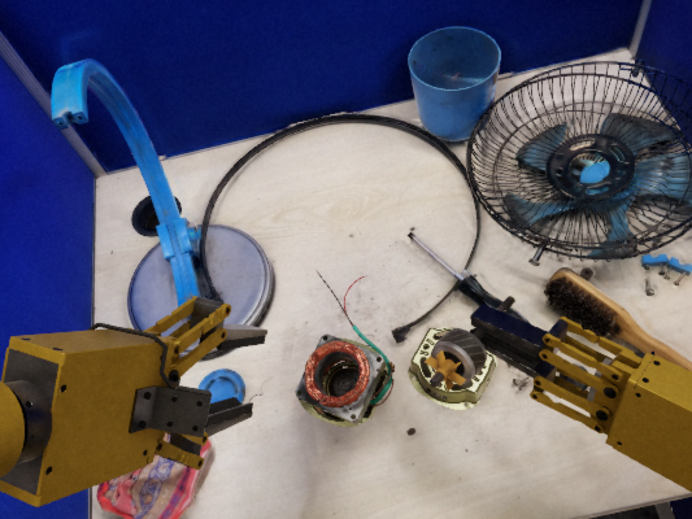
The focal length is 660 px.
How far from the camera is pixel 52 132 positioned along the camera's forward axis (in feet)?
2.892

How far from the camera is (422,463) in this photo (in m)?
0.718

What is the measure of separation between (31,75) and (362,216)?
45.2 cm

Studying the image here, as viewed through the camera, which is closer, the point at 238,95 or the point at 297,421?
the point at 297,421

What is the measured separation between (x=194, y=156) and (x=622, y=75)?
628 millimetres

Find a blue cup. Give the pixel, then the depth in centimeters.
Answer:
[444,110], 84.9 centimeters

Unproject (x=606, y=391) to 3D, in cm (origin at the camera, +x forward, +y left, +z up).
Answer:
(53.8, -21.3, -10.8)

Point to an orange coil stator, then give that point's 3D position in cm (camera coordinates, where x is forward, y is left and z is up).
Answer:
(361, 392), at (67.4, -1.6, -13.6)

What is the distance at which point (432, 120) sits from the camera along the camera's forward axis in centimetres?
87.9

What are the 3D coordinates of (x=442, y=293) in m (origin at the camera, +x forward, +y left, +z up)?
(0.812, -0.118, -0.042)

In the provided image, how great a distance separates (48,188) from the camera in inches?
32.85

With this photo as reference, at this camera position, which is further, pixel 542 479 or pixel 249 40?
pixel 249 40

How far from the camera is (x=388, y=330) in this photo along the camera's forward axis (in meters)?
0.799

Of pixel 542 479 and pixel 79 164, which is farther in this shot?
pixel 79 164

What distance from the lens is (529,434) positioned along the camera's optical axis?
71.6cm

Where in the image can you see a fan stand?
[179,262]

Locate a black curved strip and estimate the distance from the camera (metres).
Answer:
(291,130), 0.966 metres

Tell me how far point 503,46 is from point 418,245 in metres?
0.313

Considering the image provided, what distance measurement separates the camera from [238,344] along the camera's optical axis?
51.7 centimetres

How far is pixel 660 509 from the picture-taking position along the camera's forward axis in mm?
1301

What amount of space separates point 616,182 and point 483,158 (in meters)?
0.166
